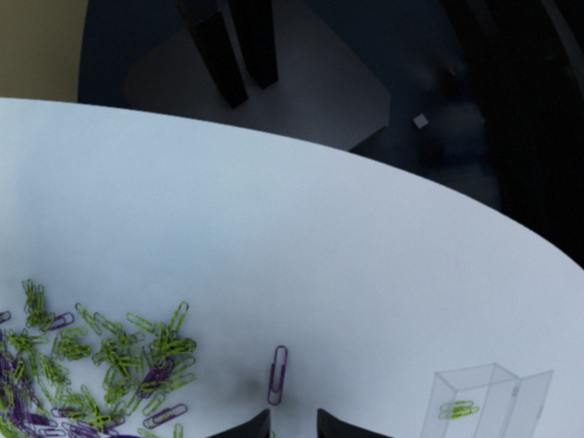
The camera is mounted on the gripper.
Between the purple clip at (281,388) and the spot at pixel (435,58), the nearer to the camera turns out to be the purple clip at (281,388).
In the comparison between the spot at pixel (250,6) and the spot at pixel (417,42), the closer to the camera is the spot at pixel (250,6).
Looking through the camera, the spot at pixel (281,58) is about 745 mm away.
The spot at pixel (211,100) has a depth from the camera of 739 mm.
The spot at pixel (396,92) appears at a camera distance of 982 mm.
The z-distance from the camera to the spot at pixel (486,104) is 967 mm.
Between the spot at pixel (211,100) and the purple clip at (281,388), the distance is 726 mm.
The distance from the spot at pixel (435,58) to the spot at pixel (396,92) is 262 mm.
